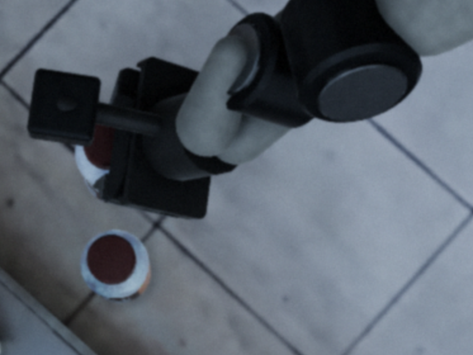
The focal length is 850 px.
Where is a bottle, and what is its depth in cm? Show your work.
Pixel: (121, 269)
Opposite edges: (92, 290), (140, 242)
Size in the image = sqrt((140 - 92)**2 + (290 - 242)**2) = 68 px
Actual size ~ 5.3 cm
Depth = focal length * actual size / size in the image = 850 * 5.3 / 68 = 66.2 cm
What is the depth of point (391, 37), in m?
0.418
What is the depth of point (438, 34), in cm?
41.2
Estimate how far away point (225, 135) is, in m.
0.519
